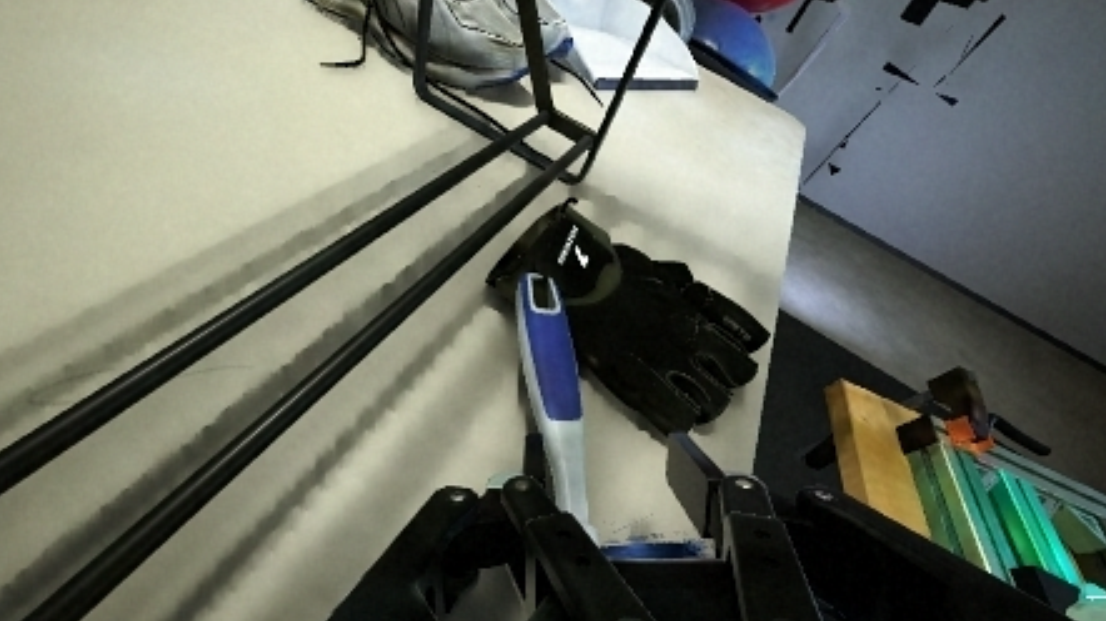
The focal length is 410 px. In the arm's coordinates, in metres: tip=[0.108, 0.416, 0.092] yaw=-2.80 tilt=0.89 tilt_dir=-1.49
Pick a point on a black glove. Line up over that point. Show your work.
Black glove: pixel (621, 304)
Where the gripper would land: (566, 484)
Error right in the image ≈ 0.035 m
Error up in the image ≈ 0.107 m
Image right, in the arm's axes = (cos(yaw), sin(yaw)) = (cos(-2.80), sin(-2.80)) = (-0.942, -0.335)
Image up, in the arm's axes = (-sin(yaw), cos(yaw)) = (0.335, -0.942)
Move = error right * image right + error up * image up = 0.035 * (-0.942, -0.335) + 0.107 * (0.335, -0.942) = (0.003, -0.113) m
Target = tip + move = (0.108, 0.416) + (0.003, -0.113) = (0.111, 0.303) m
Length of the move = sqrt(0.003^2 + (-0.113)^2) = 0.113 m
Lined up already (within 0.02 m)? 0.113 >= 0.02, so no
